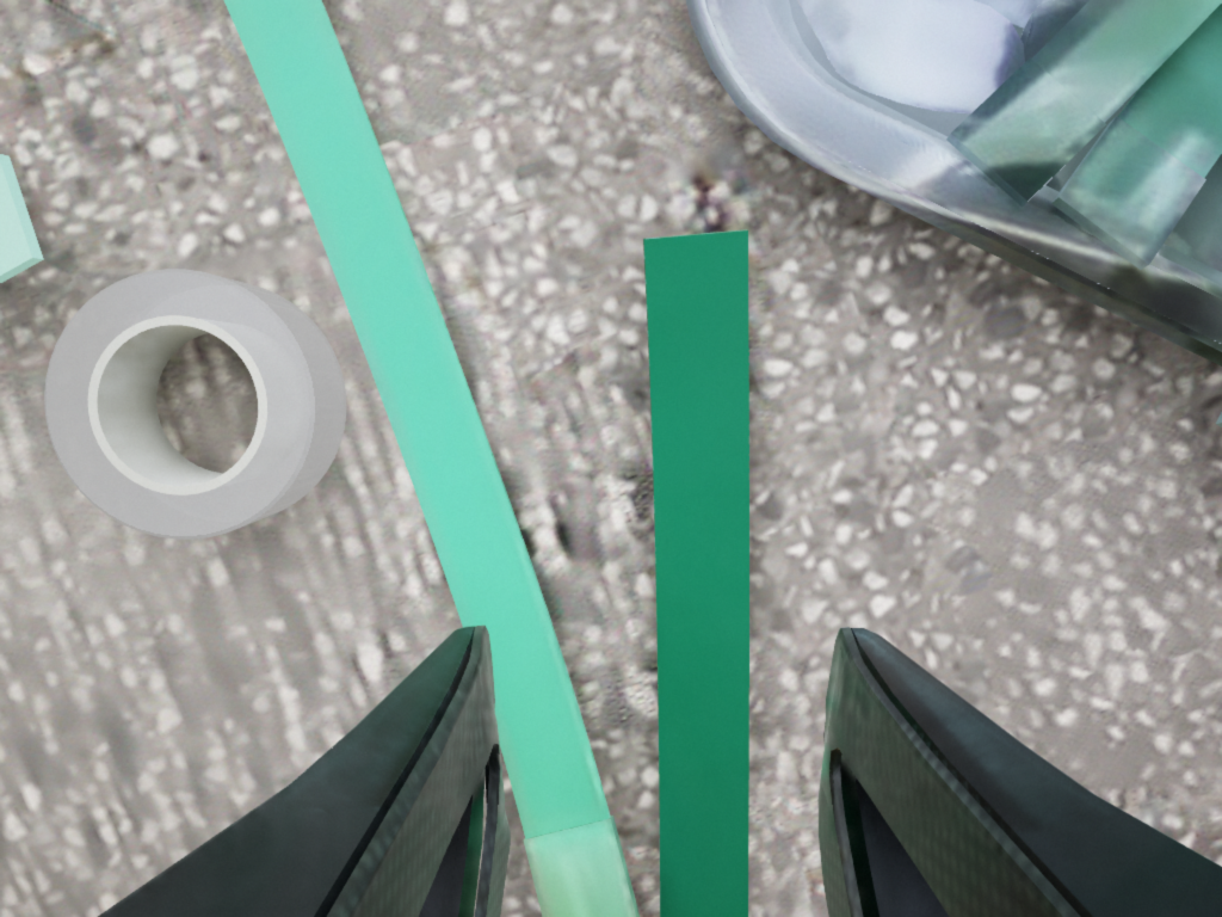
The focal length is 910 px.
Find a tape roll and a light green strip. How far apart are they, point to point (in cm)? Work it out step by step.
Tape roll: pixel (133, 484), depth ≈ 13.9 cm
Light green strip: pixel (282, 67), depth ≈ 15.0 cm
Gap in the image plane ≈ 7.1 cm
Depth gap = 15.0 - 13.9 = 1.1 cm
Straight-line distance = √(gap in the image plane² + depth gap²) = √(7.1² + 1.1²) = 7.2 cm
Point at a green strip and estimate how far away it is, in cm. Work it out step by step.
Position in the image: (710, 730)
Edge pixels: (655, 574), (749, 573)
Size in pixels = √((749 - 655)² + (574 - 573)²) = 94 px
True size ≈ 1.6 cm
Depth = focal length · true size / size in pixels = 910 · 1.6 / 94 = 15.5 cm
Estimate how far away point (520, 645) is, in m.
0.154
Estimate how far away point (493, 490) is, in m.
0.155
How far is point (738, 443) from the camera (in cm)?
14.8
